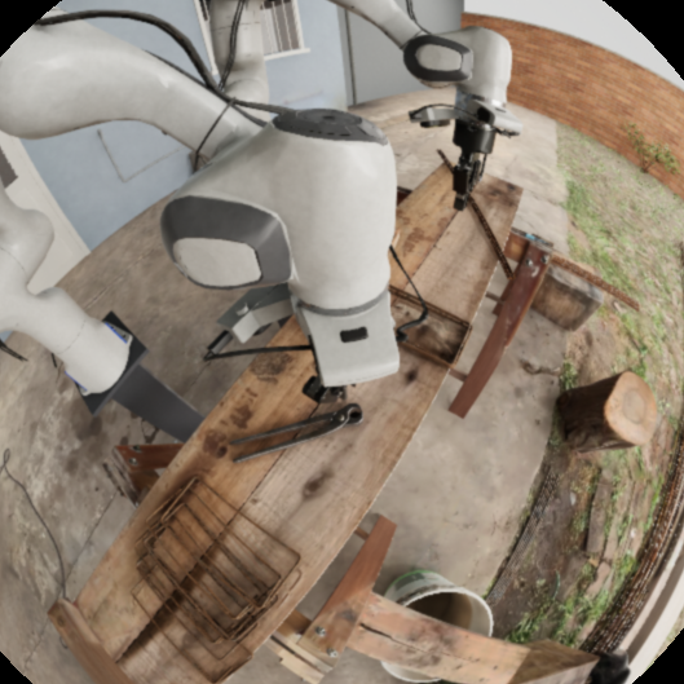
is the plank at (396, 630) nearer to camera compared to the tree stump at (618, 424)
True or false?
true
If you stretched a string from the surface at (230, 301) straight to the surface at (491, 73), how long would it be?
around 1577 mm
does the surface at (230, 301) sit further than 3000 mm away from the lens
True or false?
false
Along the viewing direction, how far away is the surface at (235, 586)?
around 316 mm
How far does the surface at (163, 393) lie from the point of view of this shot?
around 741 mm
